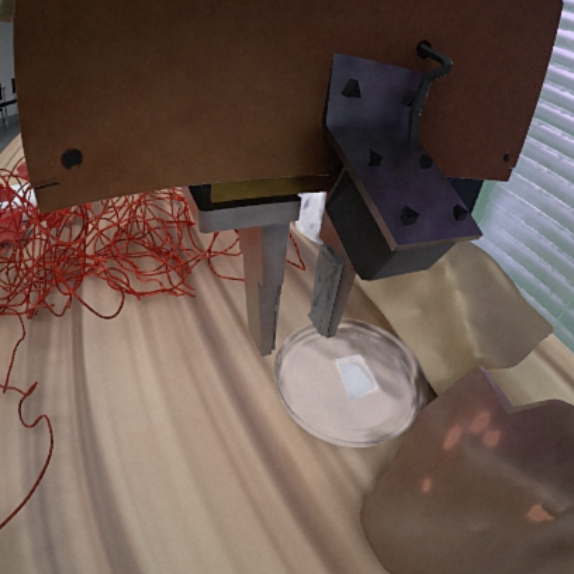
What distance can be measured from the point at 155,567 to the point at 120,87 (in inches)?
6.65

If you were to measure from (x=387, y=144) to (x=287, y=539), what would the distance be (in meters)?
0.16

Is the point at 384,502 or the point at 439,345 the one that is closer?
the point at 384,502

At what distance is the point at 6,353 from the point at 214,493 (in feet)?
0.58

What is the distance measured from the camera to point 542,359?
0.23m

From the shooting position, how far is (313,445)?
16.7cm

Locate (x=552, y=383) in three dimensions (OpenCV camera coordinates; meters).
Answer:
(0.205, 0.072, 0.208)

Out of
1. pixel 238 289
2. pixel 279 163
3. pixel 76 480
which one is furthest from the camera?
pixel 238 289

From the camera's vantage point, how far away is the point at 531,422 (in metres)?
0.11

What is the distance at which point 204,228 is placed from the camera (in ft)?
0.27

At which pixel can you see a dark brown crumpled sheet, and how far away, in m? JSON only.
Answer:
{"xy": [528, 519], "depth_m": 0.088}

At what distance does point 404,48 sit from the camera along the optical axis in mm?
69

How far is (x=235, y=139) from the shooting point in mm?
70

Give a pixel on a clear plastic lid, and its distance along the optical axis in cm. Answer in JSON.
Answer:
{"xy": [336, 391], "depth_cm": 19.4}

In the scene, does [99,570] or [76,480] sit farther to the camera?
[76,480]

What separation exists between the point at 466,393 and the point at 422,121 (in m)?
0.11

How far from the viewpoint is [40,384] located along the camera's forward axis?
0.17 m

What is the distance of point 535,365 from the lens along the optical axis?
8.77 inches

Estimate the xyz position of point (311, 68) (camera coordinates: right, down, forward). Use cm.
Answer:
(0.4, -4.7, 6.5)
